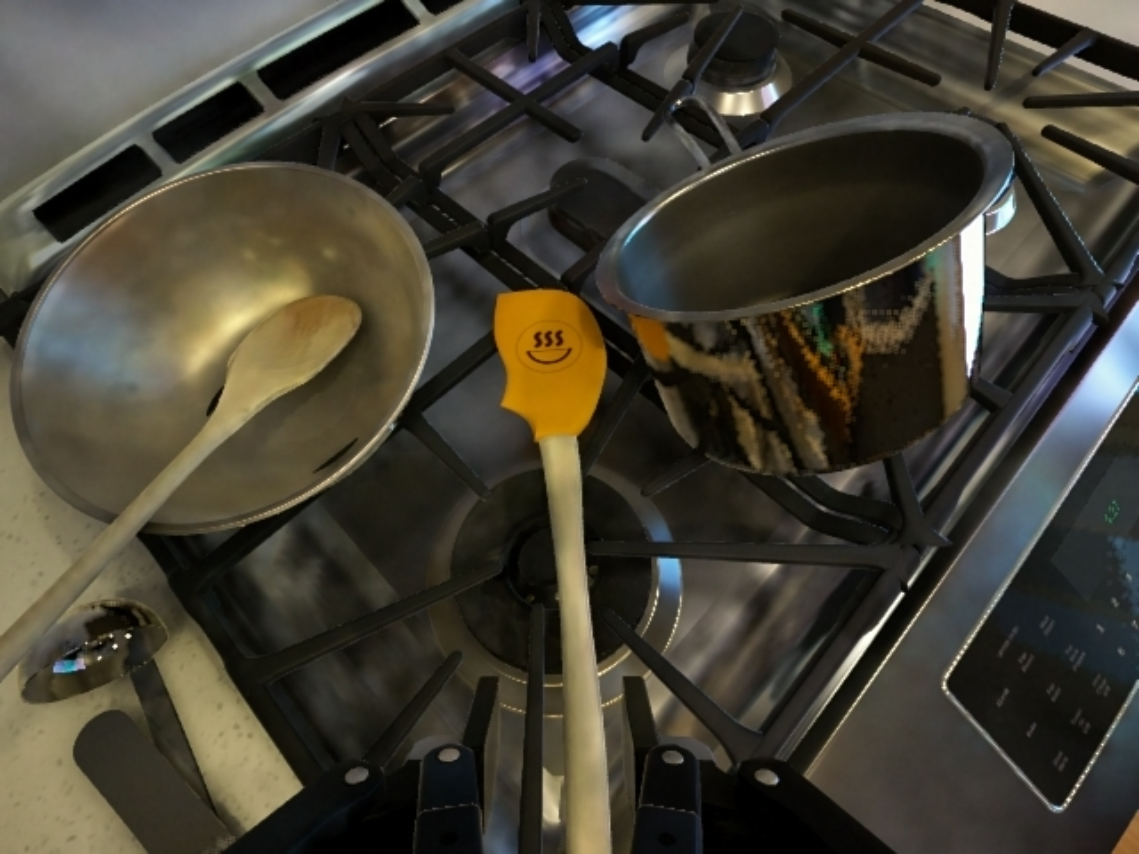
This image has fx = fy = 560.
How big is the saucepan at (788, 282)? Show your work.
Real size ~ 16.7 cm
Endpoints: (601, 252), (984, 314)
Size in pixels = sqrt((984 - 601)**2 + (314 - 252)**2) = 388 px
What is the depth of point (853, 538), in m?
0.29
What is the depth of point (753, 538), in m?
0.36
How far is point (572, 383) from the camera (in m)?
0.32
